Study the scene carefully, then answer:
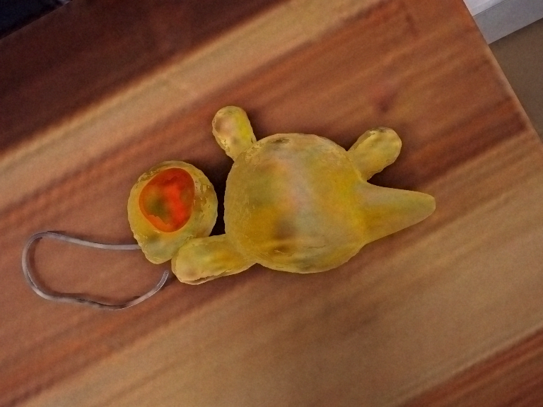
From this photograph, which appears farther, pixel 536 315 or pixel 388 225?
pixel 536 315

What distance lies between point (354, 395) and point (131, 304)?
78mm

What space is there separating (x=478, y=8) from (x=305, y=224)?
0.116 m

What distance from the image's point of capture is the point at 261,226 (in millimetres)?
108

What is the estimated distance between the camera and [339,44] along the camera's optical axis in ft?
0.467

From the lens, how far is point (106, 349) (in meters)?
0.141

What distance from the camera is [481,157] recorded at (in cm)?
14.2

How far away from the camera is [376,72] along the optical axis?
0.142 m

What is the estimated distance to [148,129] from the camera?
5.60 inches

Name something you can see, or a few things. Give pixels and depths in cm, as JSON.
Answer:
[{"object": "yellow plush toy", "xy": [273, 222], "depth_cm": 10.7}]

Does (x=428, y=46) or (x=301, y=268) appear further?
(x=428, y=46)

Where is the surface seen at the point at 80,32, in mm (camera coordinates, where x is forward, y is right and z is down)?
(142, -63, -57)

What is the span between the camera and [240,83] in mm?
142

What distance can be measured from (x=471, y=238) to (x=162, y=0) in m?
0.129

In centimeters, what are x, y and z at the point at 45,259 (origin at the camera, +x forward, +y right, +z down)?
(14.2, -7.4, 1.9)

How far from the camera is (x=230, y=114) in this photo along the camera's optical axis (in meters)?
0.127

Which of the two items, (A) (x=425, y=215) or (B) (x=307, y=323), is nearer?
(A) (x=425, y=215)

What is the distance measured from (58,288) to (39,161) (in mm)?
42
